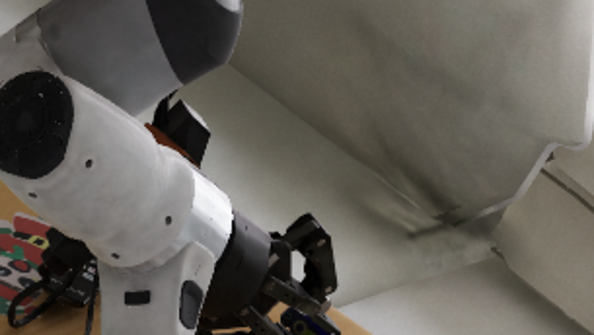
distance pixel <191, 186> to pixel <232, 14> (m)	0.12
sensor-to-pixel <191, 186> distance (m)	1.79
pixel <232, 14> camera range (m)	1.78
